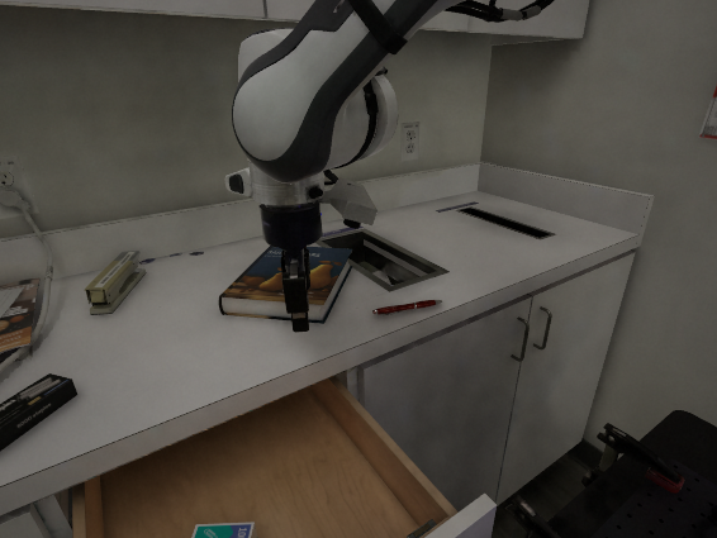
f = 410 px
For this image, determine the depth of point (636,195). Measure in centimetres.
106.1 cm
For this image, determine the depth of point (171,429). Measure in centimetres.
53.4 cm
For this image, determine the depth of the magazine @ (22,325). Measure in centimetres.
69.6 cm
